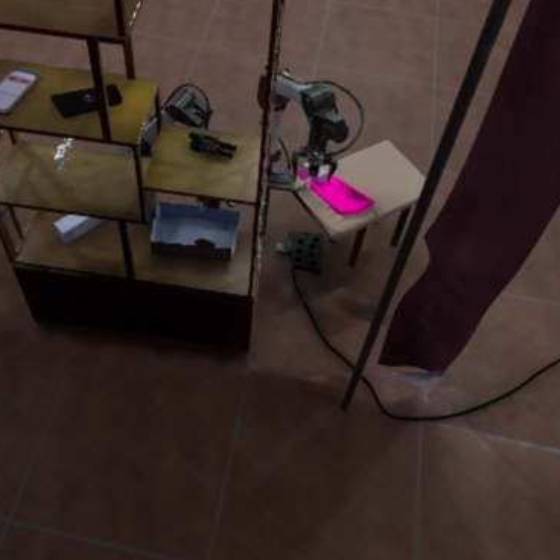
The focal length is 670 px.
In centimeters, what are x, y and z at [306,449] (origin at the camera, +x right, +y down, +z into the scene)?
(8.7, 56.1, 224.7)

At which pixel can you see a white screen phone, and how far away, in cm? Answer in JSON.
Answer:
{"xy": [2, 99], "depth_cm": 164.4}

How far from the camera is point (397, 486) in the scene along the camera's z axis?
220.7 cm

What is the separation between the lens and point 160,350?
240.4 centimetres

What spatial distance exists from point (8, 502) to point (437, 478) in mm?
1363

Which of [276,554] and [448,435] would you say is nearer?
[276,554]

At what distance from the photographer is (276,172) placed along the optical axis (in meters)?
2.386

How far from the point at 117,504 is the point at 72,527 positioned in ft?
0.480

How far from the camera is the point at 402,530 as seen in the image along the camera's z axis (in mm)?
2130

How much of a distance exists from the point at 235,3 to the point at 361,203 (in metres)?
1.878

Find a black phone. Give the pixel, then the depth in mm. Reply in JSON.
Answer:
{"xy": [84, 99], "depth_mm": 1670}

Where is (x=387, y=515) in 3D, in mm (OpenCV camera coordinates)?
(337, 738, 2152)

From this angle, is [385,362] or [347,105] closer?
[385,362]

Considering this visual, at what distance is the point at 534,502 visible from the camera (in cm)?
221.7

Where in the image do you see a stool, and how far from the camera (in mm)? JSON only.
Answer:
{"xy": [396, 172], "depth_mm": 2536}

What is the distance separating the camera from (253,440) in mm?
2248

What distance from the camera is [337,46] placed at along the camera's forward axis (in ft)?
11.521

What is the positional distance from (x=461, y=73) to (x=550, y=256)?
119.0 centimetres

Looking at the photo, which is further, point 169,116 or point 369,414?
point 369,414

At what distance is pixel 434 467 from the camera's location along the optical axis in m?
2.252
